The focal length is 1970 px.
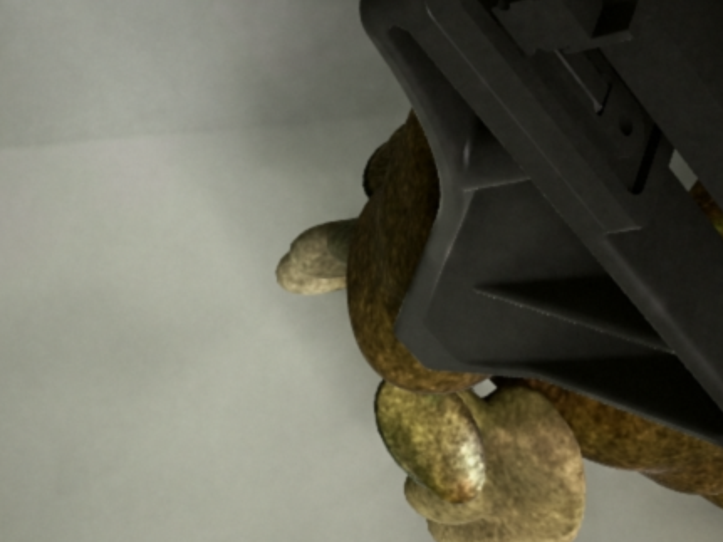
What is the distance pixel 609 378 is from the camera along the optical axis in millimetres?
328

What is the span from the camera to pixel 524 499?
402mm

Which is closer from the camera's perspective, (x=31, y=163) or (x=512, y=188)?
(x=512, y=188)

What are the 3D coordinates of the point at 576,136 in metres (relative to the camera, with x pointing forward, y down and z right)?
(0.260, -0.018, 0.028)

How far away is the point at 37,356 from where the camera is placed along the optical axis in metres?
0.505

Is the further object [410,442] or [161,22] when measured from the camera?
[161,22]

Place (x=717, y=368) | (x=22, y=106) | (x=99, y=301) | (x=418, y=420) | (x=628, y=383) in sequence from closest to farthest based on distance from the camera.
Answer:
1. (x=717, y=368)
2. (x=628, y=383)
3. (x=418, y=420)
4. (x=99, y=301)
5. (x=22, y=106)

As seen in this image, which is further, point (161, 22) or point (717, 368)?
point (161, 22)

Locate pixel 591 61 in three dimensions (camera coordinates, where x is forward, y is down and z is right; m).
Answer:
(0.265, -0.028, 0.031)

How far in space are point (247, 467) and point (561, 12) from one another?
0.832ft

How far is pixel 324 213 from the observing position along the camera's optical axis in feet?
1.676

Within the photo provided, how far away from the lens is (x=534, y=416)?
0.393 m

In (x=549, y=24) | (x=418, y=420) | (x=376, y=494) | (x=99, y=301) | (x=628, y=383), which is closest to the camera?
(x=549, y=24)

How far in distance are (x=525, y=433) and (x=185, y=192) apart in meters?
0.160

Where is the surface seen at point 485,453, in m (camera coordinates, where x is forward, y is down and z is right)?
(0.401, 0.037, 0.025)

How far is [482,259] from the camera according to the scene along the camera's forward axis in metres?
0.322

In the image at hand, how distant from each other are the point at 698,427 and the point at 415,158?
71 millimetres

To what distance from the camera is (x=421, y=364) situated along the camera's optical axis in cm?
37.2

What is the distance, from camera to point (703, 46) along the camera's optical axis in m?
0.254

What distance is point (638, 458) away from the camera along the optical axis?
0.400 metres

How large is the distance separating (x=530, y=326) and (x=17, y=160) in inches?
9.56

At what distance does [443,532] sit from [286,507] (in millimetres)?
61

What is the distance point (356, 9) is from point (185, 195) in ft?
0.237
